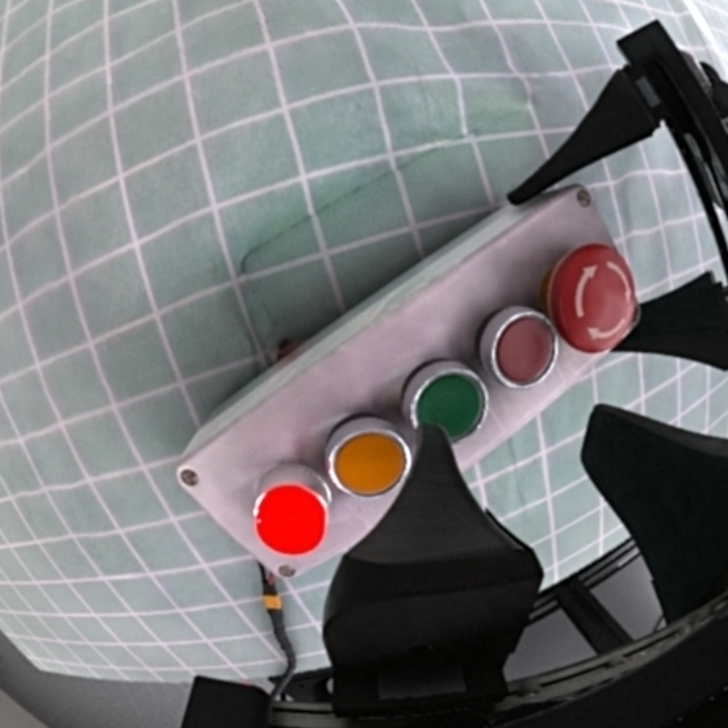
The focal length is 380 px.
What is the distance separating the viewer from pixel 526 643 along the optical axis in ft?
1.165

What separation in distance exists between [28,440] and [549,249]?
0.976ft

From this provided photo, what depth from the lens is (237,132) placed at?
154 mm

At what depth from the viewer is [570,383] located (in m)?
0.134

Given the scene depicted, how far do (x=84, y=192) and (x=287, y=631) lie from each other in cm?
30.1

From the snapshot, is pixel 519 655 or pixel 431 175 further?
pixel 519 655

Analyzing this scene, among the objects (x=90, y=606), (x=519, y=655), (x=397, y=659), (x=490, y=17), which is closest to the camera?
(x=397, y=659)

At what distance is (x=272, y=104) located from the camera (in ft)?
0.500

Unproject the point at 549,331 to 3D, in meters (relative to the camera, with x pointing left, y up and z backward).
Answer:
(-0.061, 0.010, -0.116)

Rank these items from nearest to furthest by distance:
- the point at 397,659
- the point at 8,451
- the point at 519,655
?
the point at 397,659 → the point at 8,451 → the point at 519,655

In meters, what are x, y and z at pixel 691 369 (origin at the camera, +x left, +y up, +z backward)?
(-0.254, -0.010, -0.221)

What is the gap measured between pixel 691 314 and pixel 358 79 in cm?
18.9

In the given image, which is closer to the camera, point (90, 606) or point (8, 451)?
point (8, 451)

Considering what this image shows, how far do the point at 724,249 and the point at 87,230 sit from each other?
289 millimetres

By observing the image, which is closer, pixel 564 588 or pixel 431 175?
pixel 431 175

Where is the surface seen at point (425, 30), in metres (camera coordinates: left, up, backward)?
(-0.030, 0.179, -0.149)

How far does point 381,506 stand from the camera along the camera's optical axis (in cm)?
13.5

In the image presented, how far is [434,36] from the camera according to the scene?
15.0cm

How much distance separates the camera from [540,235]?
4.70 inches

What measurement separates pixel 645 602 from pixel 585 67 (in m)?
0.665

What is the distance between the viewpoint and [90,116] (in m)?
0.138

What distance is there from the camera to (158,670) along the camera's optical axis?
0.228 m

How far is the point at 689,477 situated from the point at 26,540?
0.365 metres
